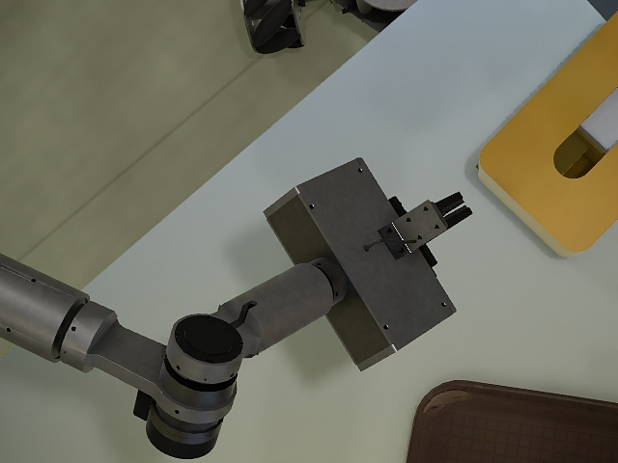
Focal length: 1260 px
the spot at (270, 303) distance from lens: 866 millimeters
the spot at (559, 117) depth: 1182 millimeters
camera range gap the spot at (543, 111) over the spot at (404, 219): 217 millimeters
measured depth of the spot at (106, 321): 867 millimeters
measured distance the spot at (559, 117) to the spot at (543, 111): 16 millimeters
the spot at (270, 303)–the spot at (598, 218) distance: 428 millimeters
